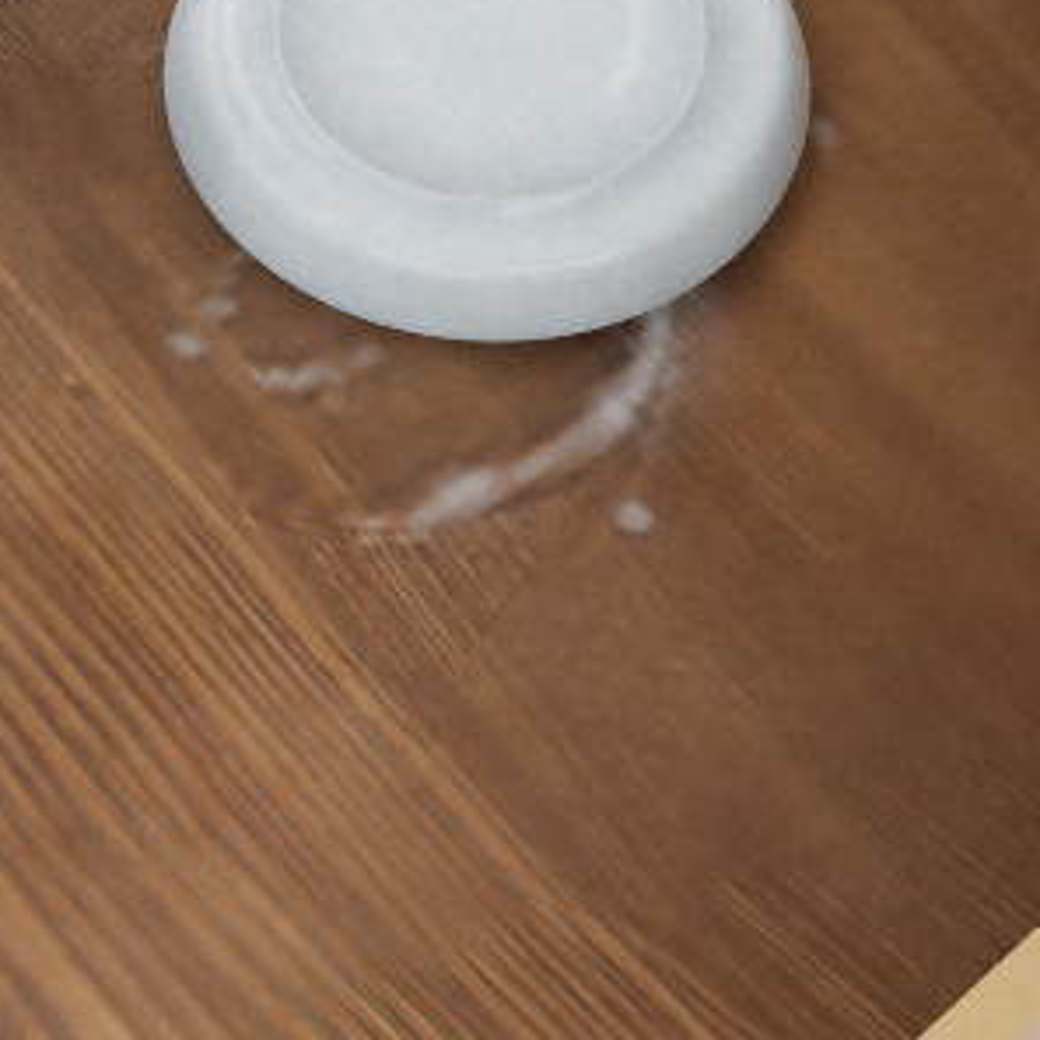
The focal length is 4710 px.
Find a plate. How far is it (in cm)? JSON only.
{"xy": [323, 71], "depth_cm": 132.0}
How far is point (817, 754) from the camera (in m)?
1.220
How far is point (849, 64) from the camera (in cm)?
134.7
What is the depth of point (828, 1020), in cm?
117.7
